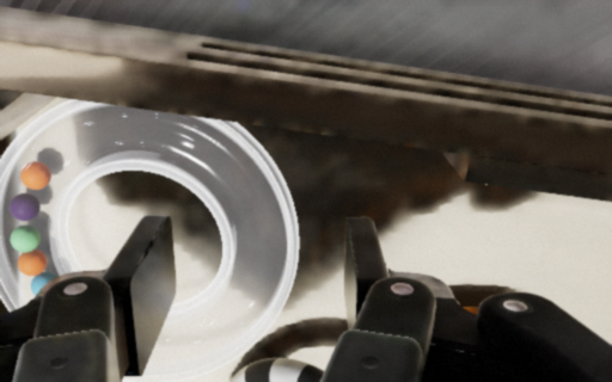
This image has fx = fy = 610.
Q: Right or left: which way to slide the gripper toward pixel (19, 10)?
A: Left.
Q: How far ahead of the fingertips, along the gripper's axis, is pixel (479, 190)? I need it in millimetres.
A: 20 mm.
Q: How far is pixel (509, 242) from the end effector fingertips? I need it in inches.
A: 2.9 in.
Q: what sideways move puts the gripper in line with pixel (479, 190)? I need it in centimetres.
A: Right: 6.1 cm.
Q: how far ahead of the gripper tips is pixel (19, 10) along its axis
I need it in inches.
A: 0.7 in.
